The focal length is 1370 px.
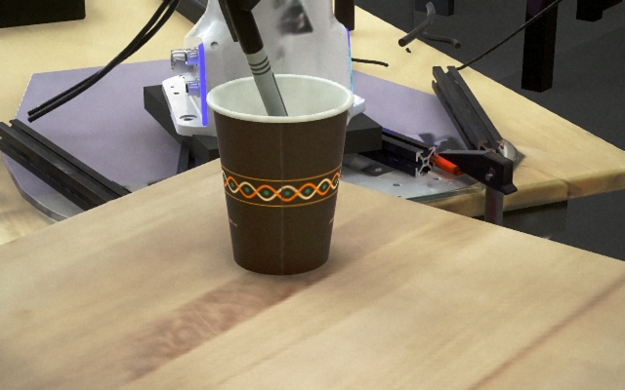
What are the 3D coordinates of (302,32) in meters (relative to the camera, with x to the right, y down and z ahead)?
(-0.009, -0.144, 1.206)

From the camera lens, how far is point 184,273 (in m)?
0.844

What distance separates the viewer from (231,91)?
85.5 cm

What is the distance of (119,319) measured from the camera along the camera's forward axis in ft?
2.577

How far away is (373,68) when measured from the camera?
1597 millimetres

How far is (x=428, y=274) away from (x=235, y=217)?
0.124 m

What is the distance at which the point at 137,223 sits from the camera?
0.917 metres

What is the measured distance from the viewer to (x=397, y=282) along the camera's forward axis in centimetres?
83.4

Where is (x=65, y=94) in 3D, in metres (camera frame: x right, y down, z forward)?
(-0.244, -0.100, 1.350)

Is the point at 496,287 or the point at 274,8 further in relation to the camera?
the point at 274,8

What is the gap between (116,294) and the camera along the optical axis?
2.674 feet

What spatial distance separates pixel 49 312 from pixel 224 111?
155 mm

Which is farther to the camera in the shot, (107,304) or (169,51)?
(169,51)

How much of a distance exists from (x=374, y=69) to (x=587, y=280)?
78.7cm

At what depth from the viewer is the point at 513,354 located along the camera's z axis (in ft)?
2.456

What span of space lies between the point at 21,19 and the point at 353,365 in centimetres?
115.1

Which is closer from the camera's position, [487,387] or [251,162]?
[487,387]
